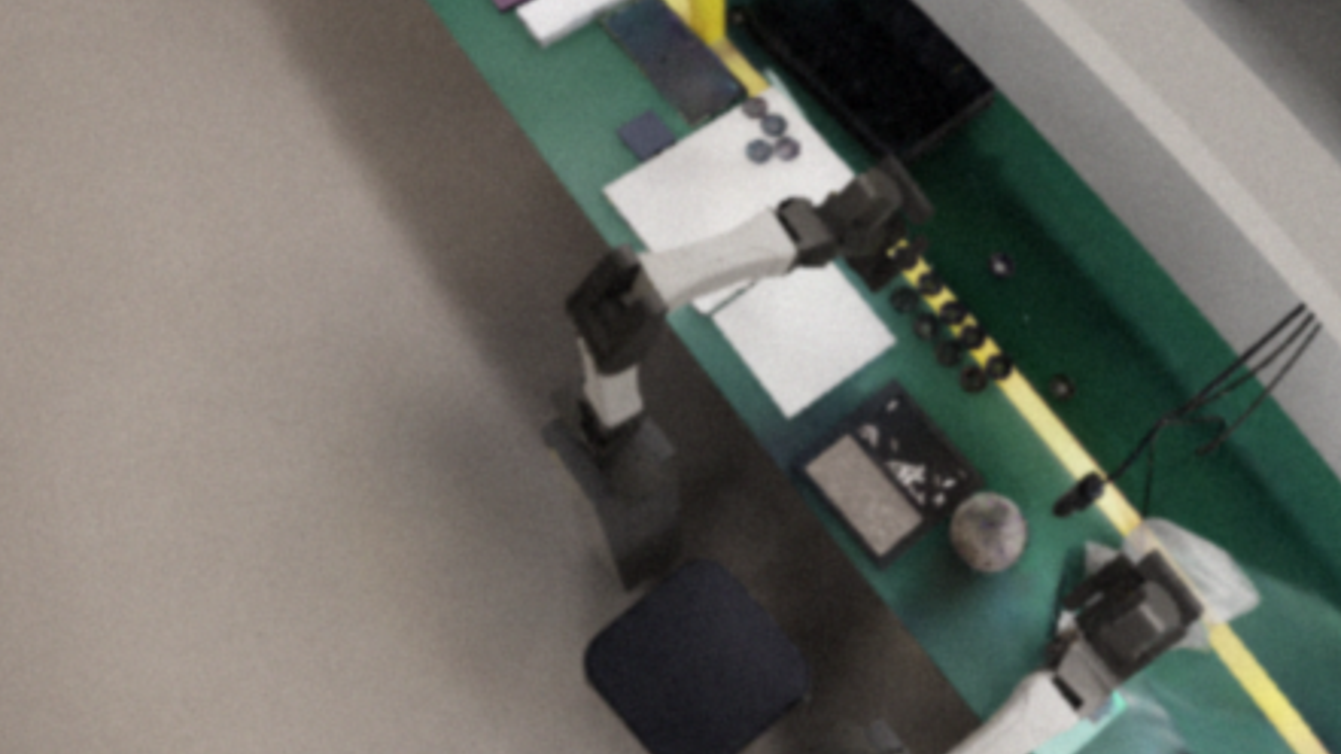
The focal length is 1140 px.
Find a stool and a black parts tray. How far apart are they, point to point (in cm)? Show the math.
Stool: pixel (691, 697), depth ≈ 174.3 cm
Black parts tray: pixel (907, 424), depth ≈ 163.2 cm
Offset in the image plane ≈ 55.7 cm
Depth offset = 174.3 − 163.2 = 11.1 cm
Total distance = √(offset in the image plane² + depth offset²) = √(55.7² + 11.1²) = 56.8 cm
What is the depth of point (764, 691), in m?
1.758
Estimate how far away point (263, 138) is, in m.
2.559
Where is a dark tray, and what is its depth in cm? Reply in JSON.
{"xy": [667, 41], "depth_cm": 185.1}
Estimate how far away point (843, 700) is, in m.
2.195
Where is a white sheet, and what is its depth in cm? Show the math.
Pixel: (798, 308)
Edge pixels: (751, 368), (854, 291)
Apparent span = √((854 − 751)² + (368 − 291)²) = 129 px
True span ≈ 19.7 cm
Distance from the camera = focal length × true span ÷ apparent span = 1140 × 19.7 ÷ 129 = 174.1 cm
